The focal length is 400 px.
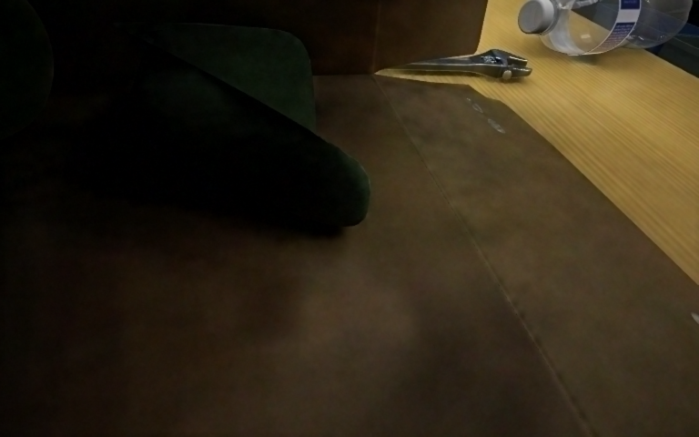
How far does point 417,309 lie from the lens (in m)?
0.13

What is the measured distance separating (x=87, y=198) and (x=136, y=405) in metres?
0.08

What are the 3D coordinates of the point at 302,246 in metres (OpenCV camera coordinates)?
(-0.017, 0.010, 0.141)

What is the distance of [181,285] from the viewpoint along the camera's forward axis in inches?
4.86

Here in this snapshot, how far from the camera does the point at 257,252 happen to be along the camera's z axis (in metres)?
0.14

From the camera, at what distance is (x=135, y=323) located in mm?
113

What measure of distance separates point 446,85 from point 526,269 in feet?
0.50

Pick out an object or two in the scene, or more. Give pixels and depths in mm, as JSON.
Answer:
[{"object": "silver wrench", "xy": [491, 64], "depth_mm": 296}]

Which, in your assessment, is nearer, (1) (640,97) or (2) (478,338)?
(2) (478,338)

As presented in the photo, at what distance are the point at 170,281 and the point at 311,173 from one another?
0.183 ft

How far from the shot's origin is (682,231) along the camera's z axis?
19.0 cm

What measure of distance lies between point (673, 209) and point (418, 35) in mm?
166

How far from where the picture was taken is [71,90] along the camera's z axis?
0.645ft

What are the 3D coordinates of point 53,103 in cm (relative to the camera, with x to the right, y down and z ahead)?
(-14.0, -5.4, 18.7)

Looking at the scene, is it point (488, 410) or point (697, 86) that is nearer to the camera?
point (488, 410)

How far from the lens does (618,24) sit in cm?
33.5

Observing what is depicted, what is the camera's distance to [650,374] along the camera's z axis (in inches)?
4.87
